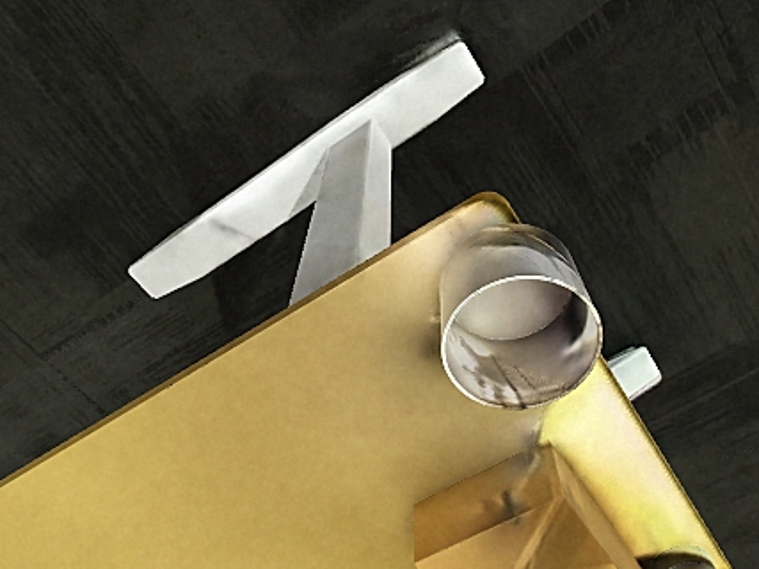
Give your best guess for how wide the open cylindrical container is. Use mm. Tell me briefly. My estimate is 90 millimetres.
